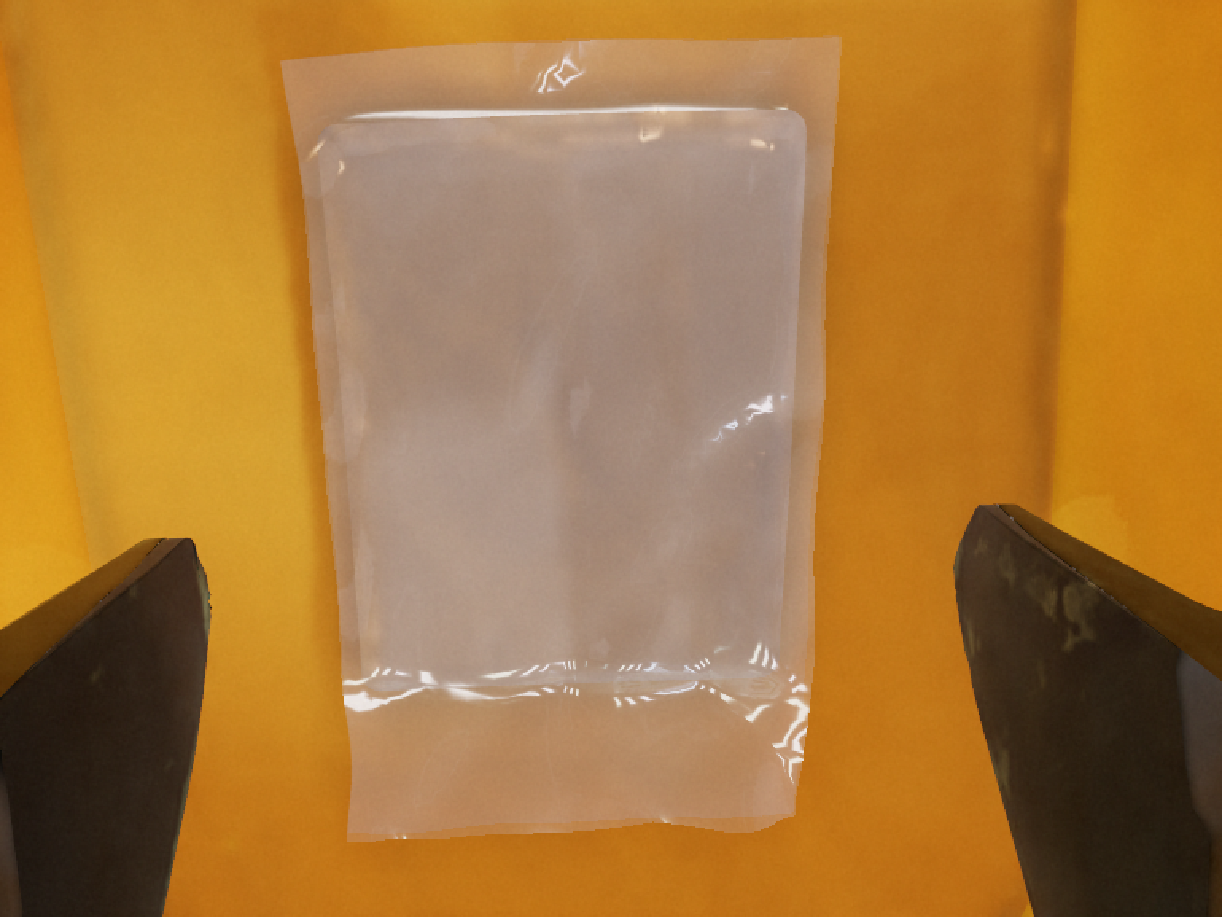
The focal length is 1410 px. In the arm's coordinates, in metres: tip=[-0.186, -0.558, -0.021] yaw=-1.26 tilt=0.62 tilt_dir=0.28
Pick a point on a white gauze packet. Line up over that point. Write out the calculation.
White gauze packet: pixel (537, 371)
Where the gripper would land: (580, 363)
Offset right in the image ≈ -0.007 m
Offset up in the image ≈ -0.001 m
Image right, in the arm's axes = (cos(yaw), sin(yaw)) = (cos(-1.26), sin(-1.26)) = (0.306, -0.952)
Image up, in the arm's axes = (-sin(yaw), cos(yaw)) = (0.952, 0.306)
Move = offset right × image right + offset up × image up = -0.007 × (0.306, -0.952) + (-0.001) × (0.952, 0.306) = (-0.003, 0.006) m
Target = tip + move = (-0.186, -0.558) + (-0.003, 0.006) = (-0.189, -0.552) m
Distance to move = √((-0.003)² + 0.006²) = 0.007 m
Lined up before the move (within 0.02 m)? 0.007 < 0.02, so yes
